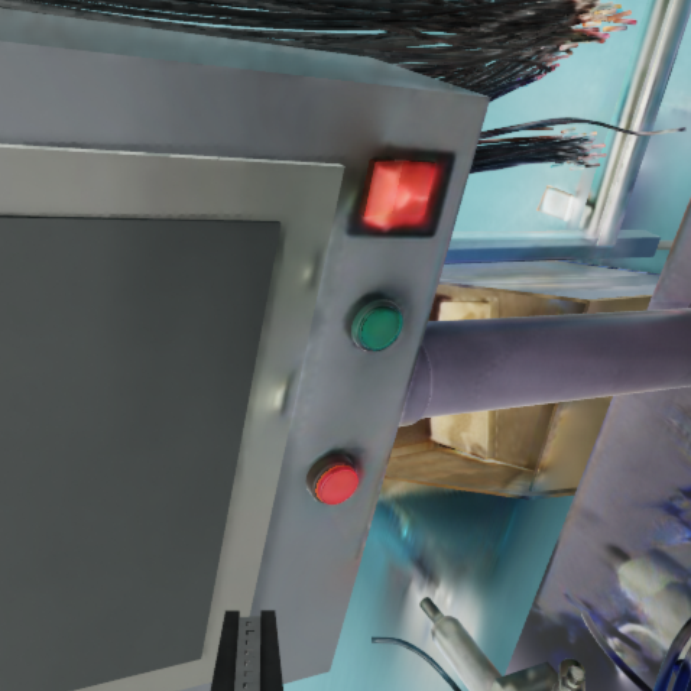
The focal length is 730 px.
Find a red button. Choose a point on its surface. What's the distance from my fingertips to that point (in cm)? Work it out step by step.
Where the fingertips would meet: at (250, 636), depth ≈ 18.3 cm
Red button: at (343, 480), depth ≈ 24.6 cm
Ahead = object depth - fingertip depth = 24.6 - 18.3 = 6.3 cm
Right of the fingertips ≈ 3.0 cm
Down from the fingertips ≈ -2.1 cm
Straight-line distance = √(ahead² + right² + down²) = √(6.3² + 3.0² + (-2.1)²) = 7.3 cm
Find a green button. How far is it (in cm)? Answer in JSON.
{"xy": [379, 328], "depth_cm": 22.8}
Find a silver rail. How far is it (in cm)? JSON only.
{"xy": [670, 15], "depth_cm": 76.7}
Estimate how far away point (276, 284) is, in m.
0.207
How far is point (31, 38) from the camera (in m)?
0.167
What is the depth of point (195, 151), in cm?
18.3
